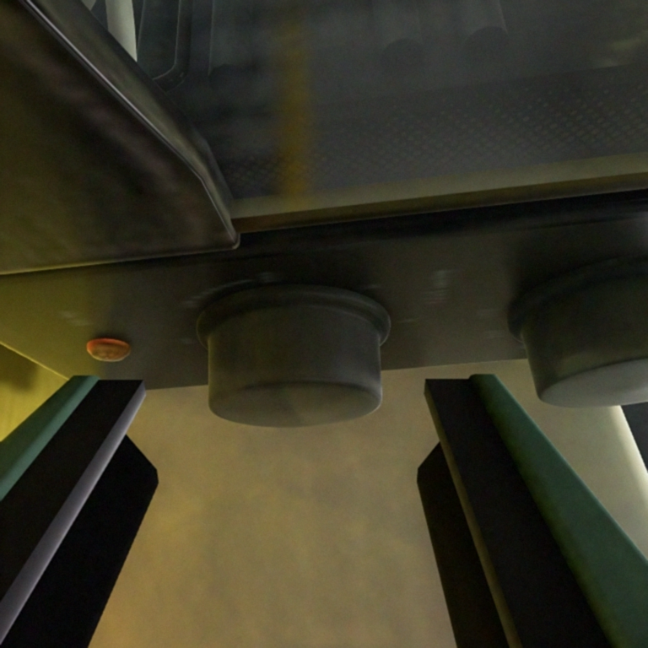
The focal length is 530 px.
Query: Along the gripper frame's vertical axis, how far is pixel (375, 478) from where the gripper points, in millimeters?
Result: 37 millimeters down
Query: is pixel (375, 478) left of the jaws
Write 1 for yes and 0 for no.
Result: 0
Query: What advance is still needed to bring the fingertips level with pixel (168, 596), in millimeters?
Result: 10 millimeters
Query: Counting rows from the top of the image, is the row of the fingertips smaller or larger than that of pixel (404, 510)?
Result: smaller
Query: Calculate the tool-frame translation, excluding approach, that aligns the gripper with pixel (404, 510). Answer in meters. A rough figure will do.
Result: 0.03 meters right, then 0.04 meters down
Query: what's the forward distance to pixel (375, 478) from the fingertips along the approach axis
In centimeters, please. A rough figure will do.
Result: 3 centimeters
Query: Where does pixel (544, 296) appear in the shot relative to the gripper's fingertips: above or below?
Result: above
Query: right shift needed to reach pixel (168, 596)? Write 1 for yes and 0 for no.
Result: 0
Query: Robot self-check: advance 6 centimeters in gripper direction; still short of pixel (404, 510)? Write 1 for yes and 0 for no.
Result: 0
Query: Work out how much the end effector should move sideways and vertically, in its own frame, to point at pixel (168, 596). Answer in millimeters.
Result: 30 millimeters left, then 55 millimeters down
